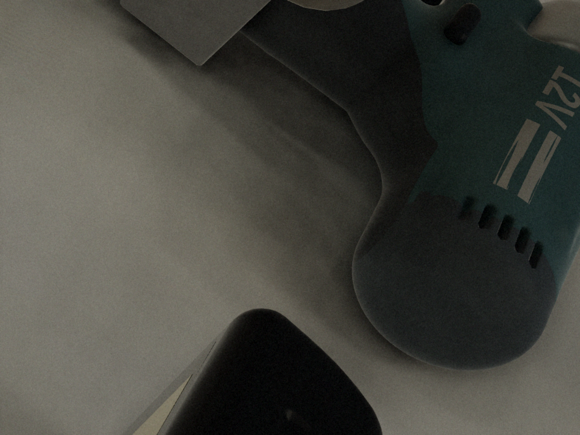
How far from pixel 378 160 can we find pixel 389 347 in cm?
5.0

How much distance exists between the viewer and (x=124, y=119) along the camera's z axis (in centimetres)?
40.7

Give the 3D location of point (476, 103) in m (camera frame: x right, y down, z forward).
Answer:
(0.048, -0.029, 0.411)

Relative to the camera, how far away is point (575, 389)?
16.92 inches

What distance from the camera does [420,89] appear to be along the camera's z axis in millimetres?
411

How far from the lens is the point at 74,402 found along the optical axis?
0.350 meters

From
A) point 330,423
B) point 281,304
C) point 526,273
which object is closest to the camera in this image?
point 330,423

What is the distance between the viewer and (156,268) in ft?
1.257

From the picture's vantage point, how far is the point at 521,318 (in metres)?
0.373

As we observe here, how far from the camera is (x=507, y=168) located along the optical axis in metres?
0.393

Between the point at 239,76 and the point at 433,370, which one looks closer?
the point at 433,370

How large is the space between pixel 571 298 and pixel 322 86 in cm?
9.7

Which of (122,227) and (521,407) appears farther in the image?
(521,407)

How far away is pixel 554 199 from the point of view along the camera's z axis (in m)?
0.394

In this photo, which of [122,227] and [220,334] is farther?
[122,227]

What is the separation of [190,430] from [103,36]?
0.180 metres

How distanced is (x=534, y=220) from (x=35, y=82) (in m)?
0.128

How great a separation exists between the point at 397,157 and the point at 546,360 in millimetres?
71

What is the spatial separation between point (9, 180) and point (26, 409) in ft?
0.201

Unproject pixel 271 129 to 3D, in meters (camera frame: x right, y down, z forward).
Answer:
(-0.005, -0.024, 0.431)

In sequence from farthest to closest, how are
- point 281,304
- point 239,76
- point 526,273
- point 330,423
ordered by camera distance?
point 239,76
point 281,304
point 526,273
point 330,423

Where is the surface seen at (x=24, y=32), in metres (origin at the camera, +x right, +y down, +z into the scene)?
(-0.068, -0.047, 0.407)

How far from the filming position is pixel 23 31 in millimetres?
407
